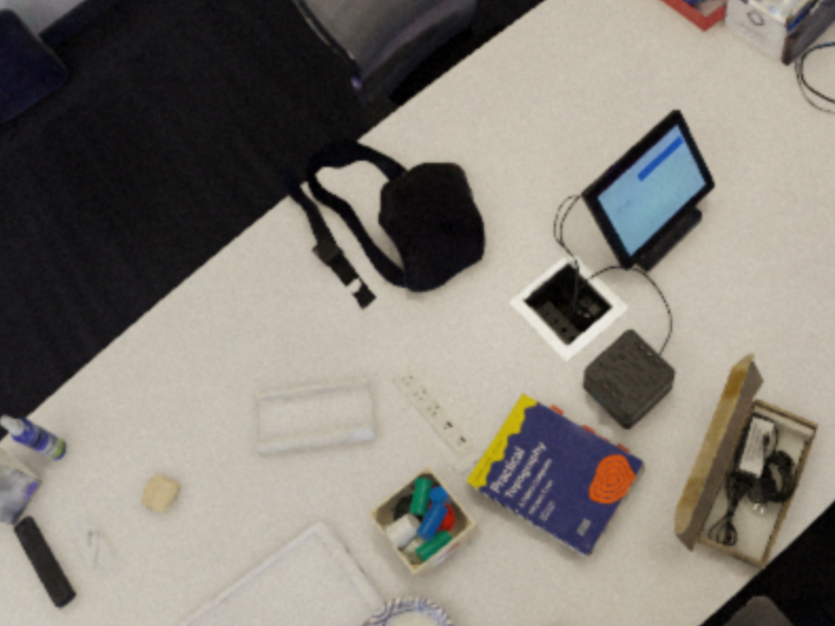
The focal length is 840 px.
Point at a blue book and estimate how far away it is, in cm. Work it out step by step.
Position in the image: (533, 455)
Edges: (496, 434), (619, 511)
Apparent span = sqrt((619 - 496)^2 + (511 - 434)^2) = 145 px
Actual span ≈ 24.5 cm
Distance from the camera = focal length * actual span / apparent span = 840 * 24.5 / 145 = 141.9 cm
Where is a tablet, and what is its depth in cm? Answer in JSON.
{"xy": [669, 157], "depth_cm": 143.5}
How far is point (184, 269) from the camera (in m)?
2.66
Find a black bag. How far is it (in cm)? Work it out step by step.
Position in the image: (432, 225)
Edges: (357, 240), (449, 163)
Apparent span = sqrt((449 - 357)^2 + (240 - 163)^2) = 120 px
Actual span ≈ 23.9 cm
Distance from the camera = focal length * actual span / apparent span = 840 * 23.9 / 120 = 167.3 cm
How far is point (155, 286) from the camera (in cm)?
266.3
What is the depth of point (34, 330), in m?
2.71
